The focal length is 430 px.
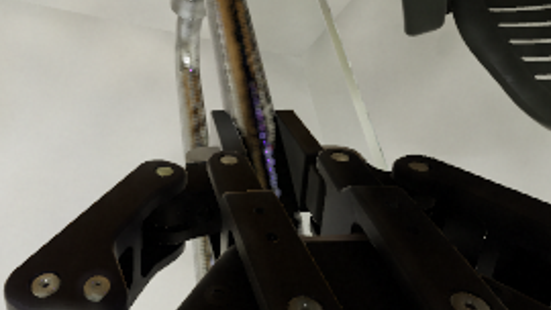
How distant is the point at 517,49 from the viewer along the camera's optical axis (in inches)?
26.41

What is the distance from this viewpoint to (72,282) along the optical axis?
76mm

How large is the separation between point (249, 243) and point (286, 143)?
0.237 ft

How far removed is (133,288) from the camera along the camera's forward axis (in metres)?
0.10

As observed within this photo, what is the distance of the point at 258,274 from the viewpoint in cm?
8.3

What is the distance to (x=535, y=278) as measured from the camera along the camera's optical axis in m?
0.13

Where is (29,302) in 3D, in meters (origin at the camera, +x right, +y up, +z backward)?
(-0.044, -0.026, -0.070)

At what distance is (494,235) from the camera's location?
12.3 cm

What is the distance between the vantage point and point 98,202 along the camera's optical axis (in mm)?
98

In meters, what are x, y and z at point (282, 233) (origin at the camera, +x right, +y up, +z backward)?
(-0.001, -0.015, -0.093)

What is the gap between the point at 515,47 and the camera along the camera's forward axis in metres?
0.67

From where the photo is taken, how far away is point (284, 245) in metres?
0.09

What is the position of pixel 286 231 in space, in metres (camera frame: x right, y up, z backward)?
(-0.001, -0.015, -0.094)
